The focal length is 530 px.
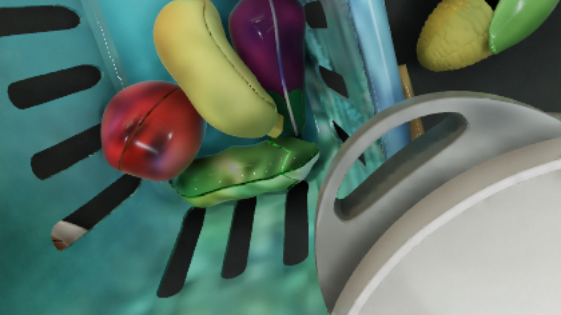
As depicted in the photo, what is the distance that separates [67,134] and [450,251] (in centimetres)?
20.1

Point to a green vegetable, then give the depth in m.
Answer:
(227,195), 0.302 m

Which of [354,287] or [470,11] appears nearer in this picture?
[354,287]

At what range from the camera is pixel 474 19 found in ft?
0.803

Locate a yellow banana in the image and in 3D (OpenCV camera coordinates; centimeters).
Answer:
[198, 67], at (-3.9, -4.3, 25.7)

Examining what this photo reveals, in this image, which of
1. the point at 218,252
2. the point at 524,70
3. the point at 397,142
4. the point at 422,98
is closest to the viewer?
the point at 422,98

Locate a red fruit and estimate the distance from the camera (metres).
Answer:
[148, 156], 0.268 metres

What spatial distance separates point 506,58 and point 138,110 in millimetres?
205

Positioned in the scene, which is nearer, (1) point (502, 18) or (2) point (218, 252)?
(1) point (502, 18)

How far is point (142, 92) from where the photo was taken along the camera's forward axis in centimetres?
27.0

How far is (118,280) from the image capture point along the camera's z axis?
266mm

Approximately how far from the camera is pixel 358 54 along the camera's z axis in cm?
17.6

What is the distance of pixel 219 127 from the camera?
0.872 feet

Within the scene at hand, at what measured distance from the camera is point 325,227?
0.101 metres

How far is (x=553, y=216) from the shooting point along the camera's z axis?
145 millimetres

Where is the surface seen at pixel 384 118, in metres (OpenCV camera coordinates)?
(0.019, -0.007, 0.095)

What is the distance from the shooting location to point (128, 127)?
264 millimetres

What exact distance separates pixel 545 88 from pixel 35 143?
0.272 metres

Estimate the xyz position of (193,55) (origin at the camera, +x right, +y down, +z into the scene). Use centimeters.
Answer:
(-4.2, -4.9, 25.7)

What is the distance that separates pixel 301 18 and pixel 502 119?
188 millimetres
